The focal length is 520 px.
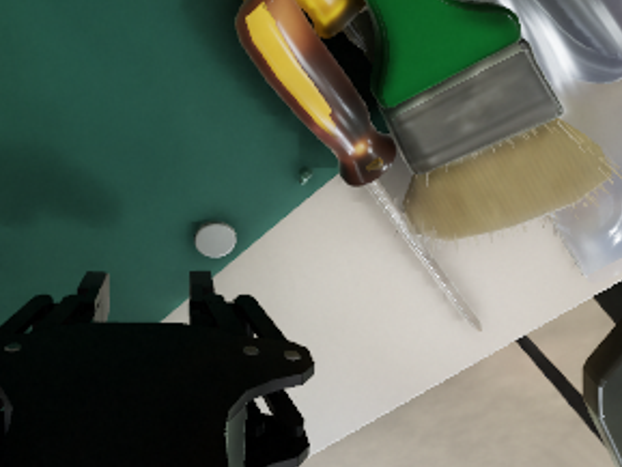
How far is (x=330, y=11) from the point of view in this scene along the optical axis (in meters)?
0.182

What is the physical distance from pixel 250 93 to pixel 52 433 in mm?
154

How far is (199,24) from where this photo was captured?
0.630 feet

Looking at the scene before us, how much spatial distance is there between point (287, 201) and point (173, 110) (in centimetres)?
6.9

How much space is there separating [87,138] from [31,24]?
5.3 cm

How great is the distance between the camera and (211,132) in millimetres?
220

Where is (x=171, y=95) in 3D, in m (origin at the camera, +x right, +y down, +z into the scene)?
(-0.061, -0.058, 0.206)

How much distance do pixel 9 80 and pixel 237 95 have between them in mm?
95

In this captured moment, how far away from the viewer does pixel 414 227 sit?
0.819ft

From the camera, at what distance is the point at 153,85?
7.94 inches

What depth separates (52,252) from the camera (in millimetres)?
239

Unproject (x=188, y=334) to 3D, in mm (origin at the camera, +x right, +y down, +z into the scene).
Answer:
(-35, 27, 140)

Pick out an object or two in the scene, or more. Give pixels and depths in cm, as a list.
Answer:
- green paint brush [489,85]: 20.5 cm

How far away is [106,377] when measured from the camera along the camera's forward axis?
11.6cm

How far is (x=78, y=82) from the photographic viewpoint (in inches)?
7.62
